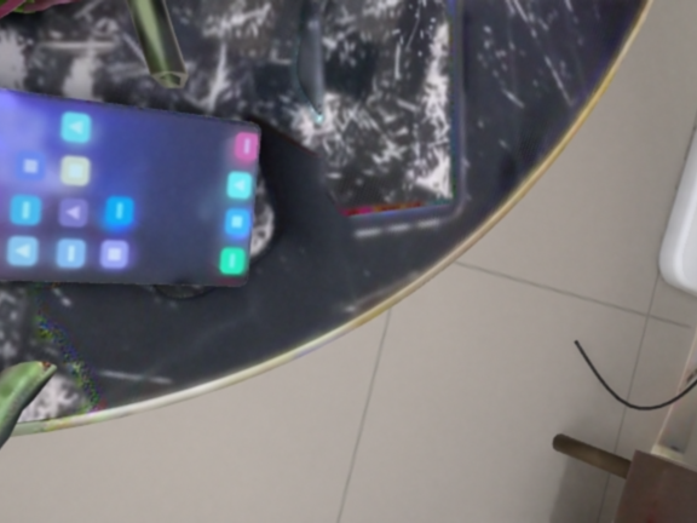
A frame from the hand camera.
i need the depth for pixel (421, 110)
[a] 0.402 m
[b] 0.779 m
[a]
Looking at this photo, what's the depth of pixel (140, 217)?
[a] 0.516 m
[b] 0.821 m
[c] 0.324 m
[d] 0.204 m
[c]
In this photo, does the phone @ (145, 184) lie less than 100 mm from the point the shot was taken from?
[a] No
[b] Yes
[a]
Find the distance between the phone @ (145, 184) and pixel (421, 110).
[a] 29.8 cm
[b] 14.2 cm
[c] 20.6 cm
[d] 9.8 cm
[b]
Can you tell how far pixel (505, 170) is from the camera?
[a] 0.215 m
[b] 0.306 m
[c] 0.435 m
[c]
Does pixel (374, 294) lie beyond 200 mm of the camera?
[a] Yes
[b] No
[a]
